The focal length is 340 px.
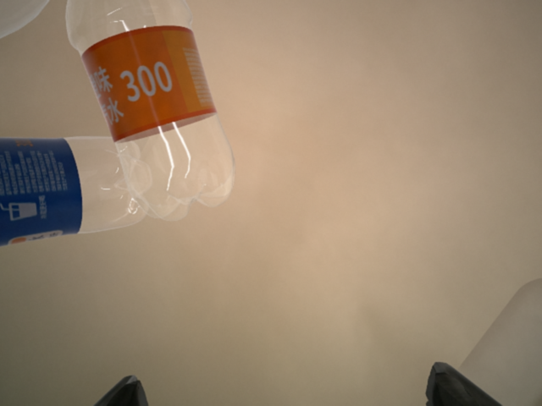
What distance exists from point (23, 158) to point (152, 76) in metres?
0.080

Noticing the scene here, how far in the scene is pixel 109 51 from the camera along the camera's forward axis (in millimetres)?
149

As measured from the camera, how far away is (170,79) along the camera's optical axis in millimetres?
156

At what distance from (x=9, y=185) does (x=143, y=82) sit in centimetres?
8.2

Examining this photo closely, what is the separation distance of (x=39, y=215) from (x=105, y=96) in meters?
0.071

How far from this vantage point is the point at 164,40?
0.506 ft

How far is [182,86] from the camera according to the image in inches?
6.31

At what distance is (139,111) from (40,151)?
65mm

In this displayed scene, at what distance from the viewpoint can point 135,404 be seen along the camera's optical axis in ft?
0.288

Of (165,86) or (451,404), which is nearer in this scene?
(451,404)

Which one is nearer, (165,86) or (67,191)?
(165,86)

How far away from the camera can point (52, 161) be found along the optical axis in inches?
6.86

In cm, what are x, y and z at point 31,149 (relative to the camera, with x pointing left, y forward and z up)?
(12.5, 17.2, 2.8)

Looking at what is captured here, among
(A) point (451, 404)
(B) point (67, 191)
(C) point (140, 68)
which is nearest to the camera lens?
(A) point (451, 404)

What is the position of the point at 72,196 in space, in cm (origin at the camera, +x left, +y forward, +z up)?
(10.7, 17.8, 0.4)

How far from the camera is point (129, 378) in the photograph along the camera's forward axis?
89 millimetres

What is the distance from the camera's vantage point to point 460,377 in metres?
0.082
